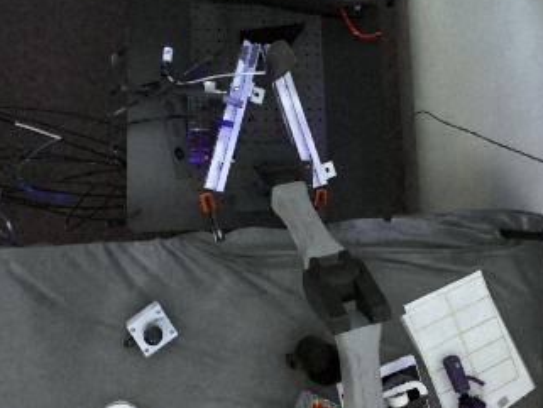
- does the spot at pixel (450, 209) sit closer to the lens than the push-button box at (141, 327) does
Format: JSON
- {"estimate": false}
- How far from the white label sheets at (449, 314) is the spot at pixel (65, 356) in m? A rough figure will do. Format: JSON
- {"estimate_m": 0.8}
- How much more remote from the camera is the white label sheets at (449, 314) than the spot at pixel (351, 356) in m? A rough figure will do. Format: JSON
- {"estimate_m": 0.5}
- Depth reading at the spot at pixel (65, 356) in m? A rough figure will do. Format: JSON
- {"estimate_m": 1.1}
- What's the distance from my viewpoint to the spot at pixel (425, 132) in m? A rough figure will do. Format: JSON
- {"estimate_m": 1.9}
